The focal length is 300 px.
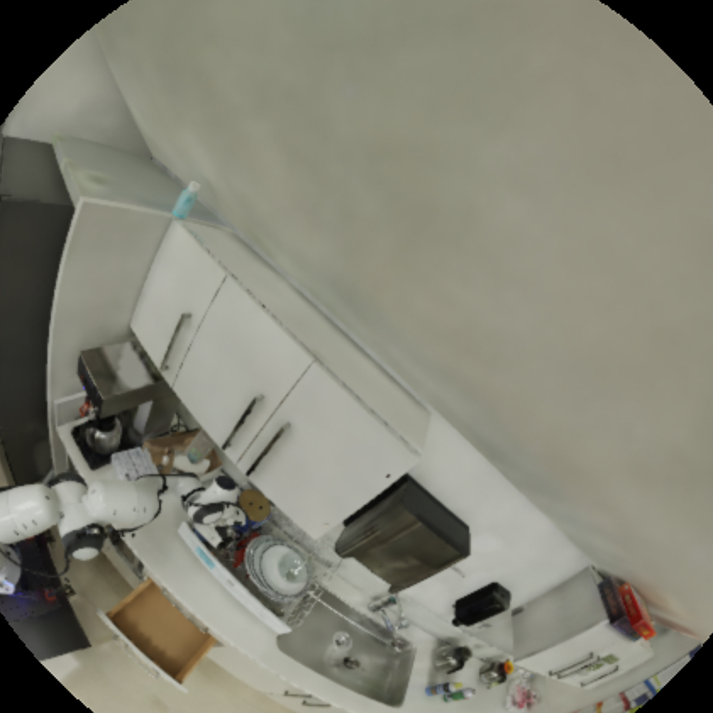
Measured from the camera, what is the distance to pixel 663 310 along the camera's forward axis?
0.182 meters

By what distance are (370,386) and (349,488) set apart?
275mm

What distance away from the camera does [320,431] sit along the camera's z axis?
2.381 ft

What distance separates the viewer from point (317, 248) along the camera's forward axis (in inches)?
27.67

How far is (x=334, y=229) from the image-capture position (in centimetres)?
57.5

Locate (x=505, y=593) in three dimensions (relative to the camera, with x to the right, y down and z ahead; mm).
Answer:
(671, 1066, 941)

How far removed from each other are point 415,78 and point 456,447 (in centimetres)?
99.8

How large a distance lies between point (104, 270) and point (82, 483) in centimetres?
61.8

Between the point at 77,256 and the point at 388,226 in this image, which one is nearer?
the point at 388,226

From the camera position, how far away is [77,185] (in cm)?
49.0

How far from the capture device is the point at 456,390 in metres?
0.720

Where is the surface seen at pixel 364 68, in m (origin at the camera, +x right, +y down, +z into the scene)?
(0.007, -0.323, 0.228)

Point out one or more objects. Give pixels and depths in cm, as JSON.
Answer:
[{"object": "drawer", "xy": [163, 635], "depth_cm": 69.4}, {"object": "cabinet door", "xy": [341, 444], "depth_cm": 71.5}]

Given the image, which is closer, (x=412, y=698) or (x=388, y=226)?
(x=388, y=226)

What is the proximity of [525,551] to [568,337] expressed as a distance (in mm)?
1111

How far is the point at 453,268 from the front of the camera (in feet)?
1.348

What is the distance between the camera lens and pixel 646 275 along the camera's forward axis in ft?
0.590

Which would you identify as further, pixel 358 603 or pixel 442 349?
pixel 358 603
